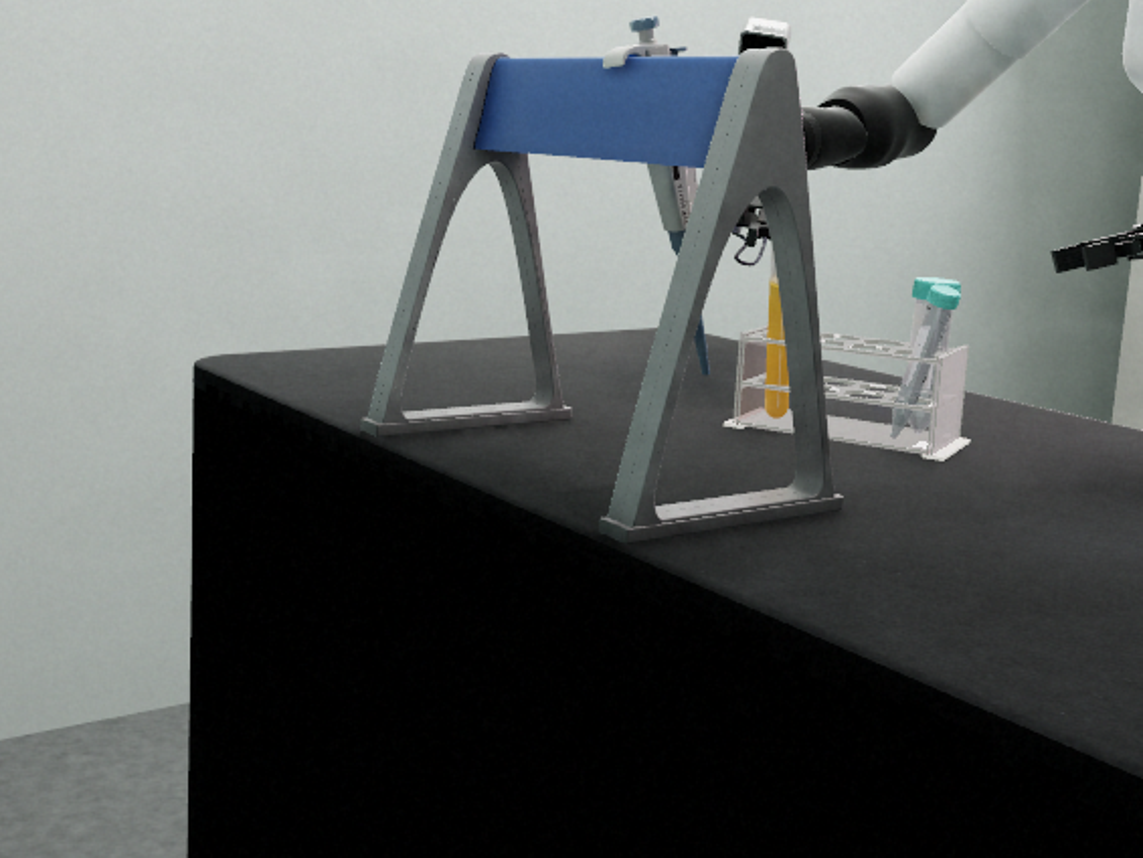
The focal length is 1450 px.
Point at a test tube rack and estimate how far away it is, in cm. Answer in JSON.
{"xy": [949, 425], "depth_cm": 106.8}
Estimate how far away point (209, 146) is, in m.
2.358
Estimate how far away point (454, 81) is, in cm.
259.3
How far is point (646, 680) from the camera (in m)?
0.774
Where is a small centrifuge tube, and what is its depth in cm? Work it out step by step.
Position in the image: (925, 347)
Edges: (923, 358), (940, 307)
Apparent size = sqrt((940 - 923)^2 + (358 - 307)^2) = 54 px
Actual size ≈ 3.9 cm
Distance from the camera = focal length * actual size / apparent size = 1450 * 3.9 / 54 = 104.7 cm
